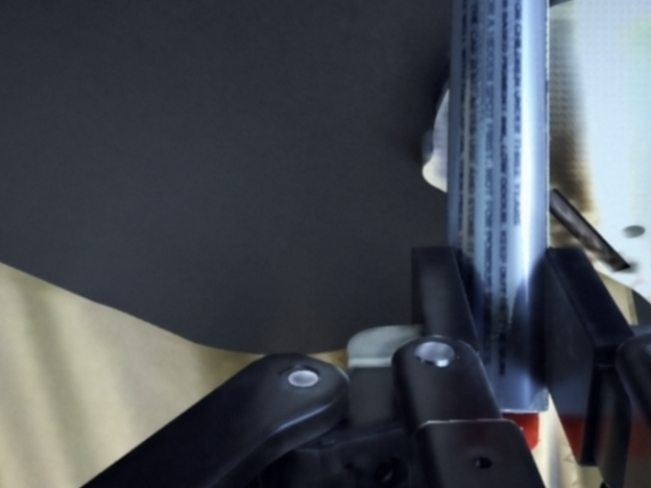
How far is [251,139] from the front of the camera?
0.458 m

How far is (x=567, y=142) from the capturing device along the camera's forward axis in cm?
42.7

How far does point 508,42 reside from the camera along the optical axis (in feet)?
0.543

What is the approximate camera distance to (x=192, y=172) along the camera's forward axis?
1.582 feet

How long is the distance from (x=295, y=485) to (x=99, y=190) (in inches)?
15.68

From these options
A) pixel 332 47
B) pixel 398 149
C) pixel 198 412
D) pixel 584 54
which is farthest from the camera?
pixel 398 149

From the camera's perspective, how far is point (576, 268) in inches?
6.22

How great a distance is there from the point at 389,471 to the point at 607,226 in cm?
39.0

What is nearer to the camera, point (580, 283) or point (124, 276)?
point (580, 283)

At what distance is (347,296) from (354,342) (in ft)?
1.494

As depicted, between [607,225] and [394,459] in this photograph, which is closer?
[394,459]

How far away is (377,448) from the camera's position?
0.397ft

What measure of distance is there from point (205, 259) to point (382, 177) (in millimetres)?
130

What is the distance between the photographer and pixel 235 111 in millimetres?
440

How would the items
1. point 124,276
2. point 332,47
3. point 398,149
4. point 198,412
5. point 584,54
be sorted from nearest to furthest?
1. point 198,412
2. point 584,54
3. point 332,47
4. point 398,149
5. point 124,276

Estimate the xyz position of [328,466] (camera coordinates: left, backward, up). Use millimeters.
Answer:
(0, -119, -28)

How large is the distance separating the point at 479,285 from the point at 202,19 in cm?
26.0

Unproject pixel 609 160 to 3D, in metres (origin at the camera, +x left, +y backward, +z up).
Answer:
(-0.132, -0.439, 0.039)

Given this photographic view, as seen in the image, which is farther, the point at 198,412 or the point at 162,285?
the point at 162,285

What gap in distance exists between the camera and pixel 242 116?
0.443 meters

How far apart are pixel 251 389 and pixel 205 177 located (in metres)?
0.376

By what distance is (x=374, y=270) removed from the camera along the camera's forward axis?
0.566m

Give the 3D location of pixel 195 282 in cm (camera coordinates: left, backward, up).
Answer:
(7.9, -58.1, -2.3)
